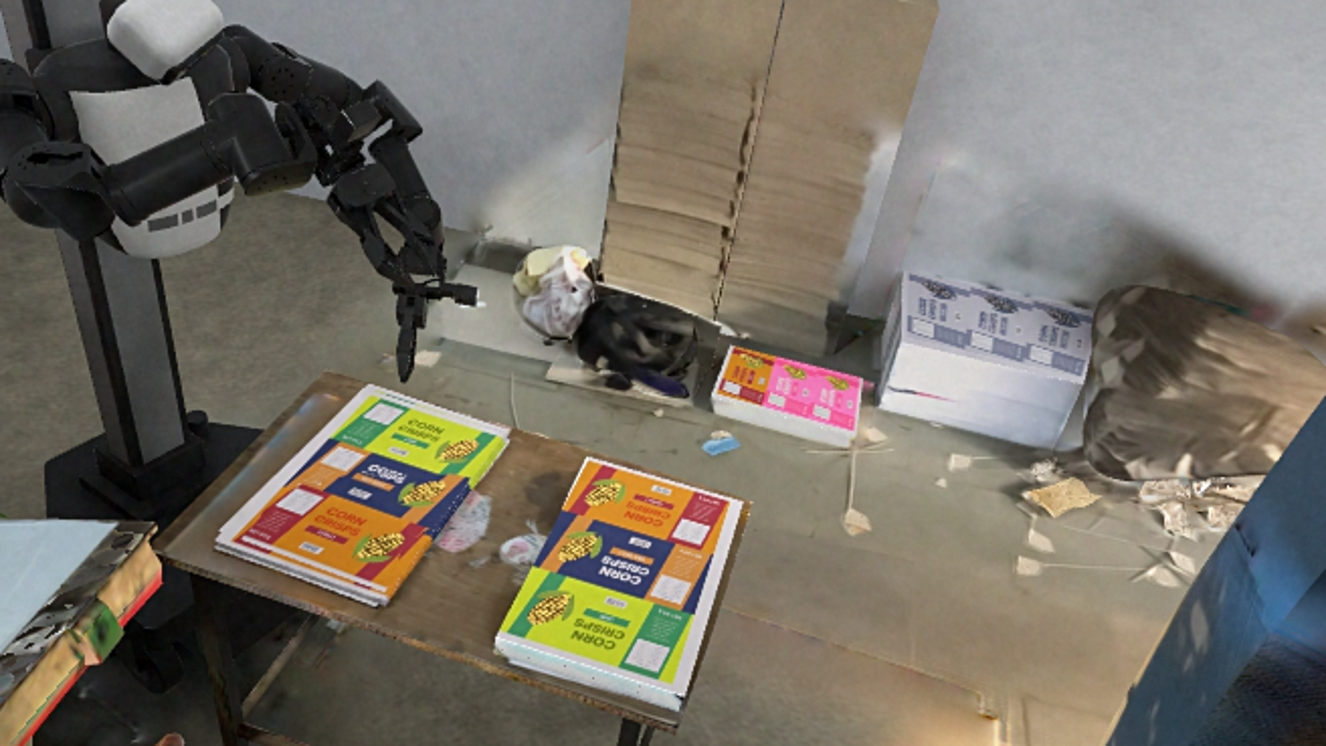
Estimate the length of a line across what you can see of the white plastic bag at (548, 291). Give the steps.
True size ≈ 30.7 cm
Endpoints: (511, 287), (594, 297)
Size in the image = √((594 − 511)² + (297 − 287)²) = 84 px
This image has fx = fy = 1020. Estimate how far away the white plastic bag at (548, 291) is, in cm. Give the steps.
Depth = focal length × true size ÷ size in the image = 1020 × 30.7 ÷ 84 = 372.8 cm
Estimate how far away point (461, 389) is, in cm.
331.5
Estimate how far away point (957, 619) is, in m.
2.855
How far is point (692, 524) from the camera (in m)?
1.885
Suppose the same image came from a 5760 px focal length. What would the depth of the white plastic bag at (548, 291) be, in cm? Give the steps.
Depth = focal length × true size ÷ size in the image = 5760 × 30.7 ÷ 84 = 2105.1 cm
